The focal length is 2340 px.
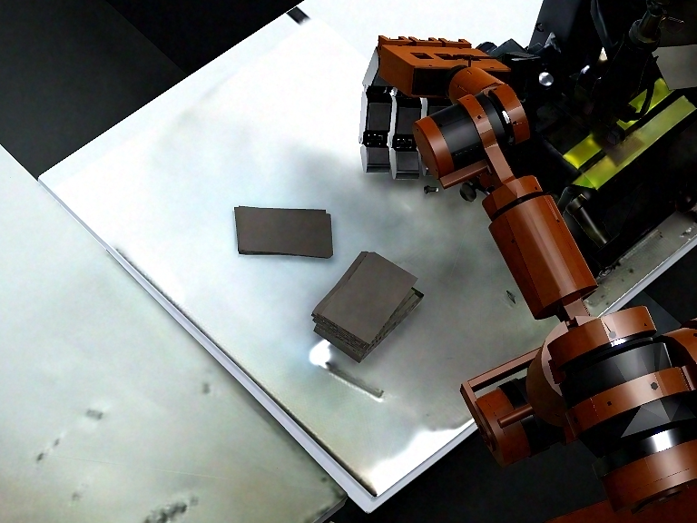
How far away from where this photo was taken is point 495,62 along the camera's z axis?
262.0 cm

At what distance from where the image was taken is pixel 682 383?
1.989 m

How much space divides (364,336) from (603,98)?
0.390m

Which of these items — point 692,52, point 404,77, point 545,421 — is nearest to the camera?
point 545,421

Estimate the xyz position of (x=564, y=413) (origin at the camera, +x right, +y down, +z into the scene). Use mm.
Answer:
(200, 141, 2170)

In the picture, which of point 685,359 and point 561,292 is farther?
point 561,292

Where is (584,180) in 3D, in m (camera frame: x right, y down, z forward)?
(0.267, -0.092, 2.655)

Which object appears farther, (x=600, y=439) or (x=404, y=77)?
(x=404, y=77)

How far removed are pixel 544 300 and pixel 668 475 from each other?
41.9 centimetres

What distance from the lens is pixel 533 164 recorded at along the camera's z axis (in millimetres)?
2711

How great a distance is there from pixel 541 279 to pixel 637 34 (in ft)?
1.186

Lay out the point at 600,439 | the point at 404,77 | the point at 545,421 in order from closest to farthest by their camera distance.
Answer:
the point at 600,439 → the point at 545,421 → the point at 404,77

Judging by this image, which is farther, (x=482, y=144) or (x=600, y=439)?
(x=482, y=144)

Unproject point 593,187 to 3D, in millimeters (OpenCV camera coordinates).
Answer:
(278, -84, 2653)

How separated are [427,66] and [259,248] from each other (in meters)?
0.294

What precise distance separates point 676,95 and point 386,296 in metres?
0.441

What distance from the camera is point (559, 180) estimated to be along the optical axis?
8.832 feet

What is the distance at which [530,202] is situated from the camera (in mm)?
2361

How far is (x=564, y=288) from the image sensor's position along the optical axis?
2.336 metres

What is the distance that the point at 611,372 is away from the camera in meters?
1.971

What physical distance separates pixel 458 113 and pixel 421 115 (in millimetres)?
390

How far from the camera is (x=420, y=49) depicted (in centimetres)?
265.9

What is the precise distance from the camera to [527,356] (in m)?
2.337
